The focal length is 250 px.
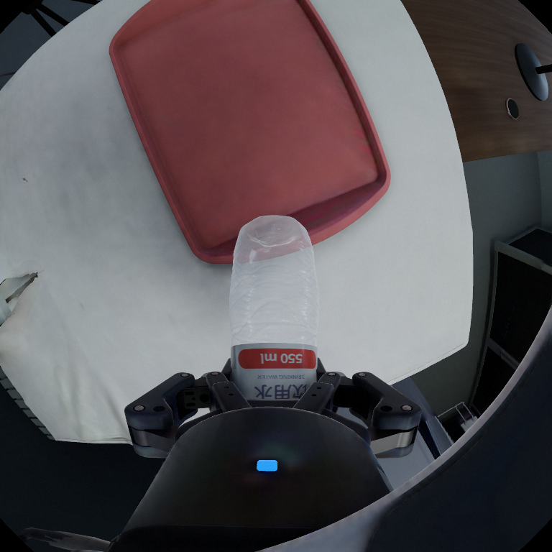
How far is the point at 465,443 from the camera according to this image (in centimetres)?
1.2

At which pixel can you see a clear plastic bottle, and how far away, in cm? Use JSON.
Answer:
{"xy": [257, 301], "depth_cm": 16.8}

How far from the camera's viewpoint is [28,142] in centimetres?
21.5

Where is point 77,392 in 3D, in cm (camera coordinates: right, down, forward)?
(-41.4, 24.2, 37.3)

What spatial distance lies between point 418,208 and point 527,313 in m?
1.408

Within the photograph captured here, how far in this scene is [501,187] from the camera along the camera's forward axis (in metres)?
1.035

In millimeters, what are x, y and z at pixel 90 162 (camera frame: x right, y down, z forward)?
(-244, -149, 247)

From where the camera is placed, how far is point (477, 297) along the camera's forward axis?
1.287 meters

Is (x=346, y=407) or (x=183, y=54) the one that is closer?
(x=346, y=407)

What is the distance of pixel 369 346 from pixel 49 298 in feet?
1.786

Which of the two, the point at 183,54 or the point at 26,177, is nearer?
the point at 183,54

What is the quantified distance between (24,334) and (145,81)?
51.6 centimetres

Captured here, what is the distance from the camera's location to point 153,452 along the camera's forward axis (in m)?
0.090

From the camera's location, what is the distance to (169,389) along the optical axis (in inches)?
4.74

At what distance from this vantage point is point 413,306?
14.15 inches

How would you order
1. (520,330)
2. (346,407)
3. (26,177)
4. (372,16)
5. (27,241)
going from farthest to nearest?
(520,330) > (27,241) > (26,177) > (372,16) > (346,407)

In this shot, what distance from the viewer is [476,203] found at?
106.5 centimetres

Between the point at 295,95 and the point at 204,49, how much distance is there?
12.9 centimetres
